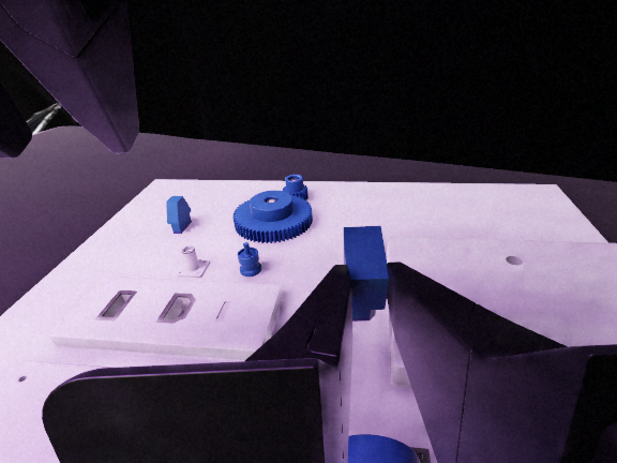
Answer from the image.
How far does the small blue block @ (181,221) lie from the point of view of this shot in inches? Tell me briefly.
11.6 inches from the camera.

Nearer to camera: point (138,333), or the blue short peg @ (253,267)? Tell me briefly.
Closer: point (138,333)

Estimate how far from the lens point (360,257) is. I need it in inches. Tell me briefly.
Around 4.4 inches.

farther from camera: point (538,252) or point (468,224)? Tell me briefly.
That's point (468,224).

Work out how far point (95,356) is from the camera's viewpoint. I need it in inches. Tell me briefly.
Depth: 7.9 inches.

